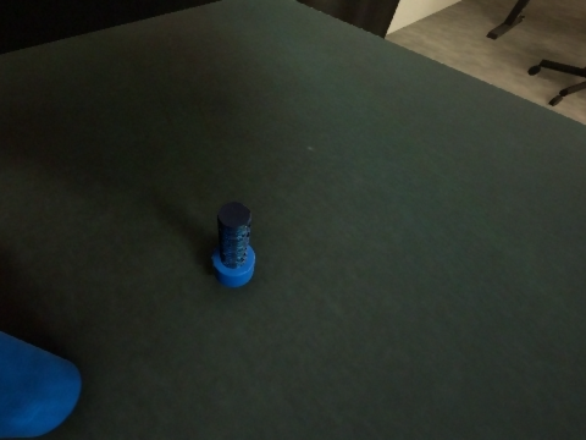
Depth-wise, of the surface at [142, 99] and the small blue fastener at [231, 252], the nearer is the small blue fastener at [231, 252].
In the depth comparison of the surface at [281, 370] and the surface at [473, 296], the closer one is the surface at [281, 370].
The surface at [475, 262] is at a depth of 0.11 m.
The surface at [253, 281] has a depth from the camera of 0.09 m.
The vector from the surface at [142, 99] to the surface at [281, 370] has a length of 0.14 m.
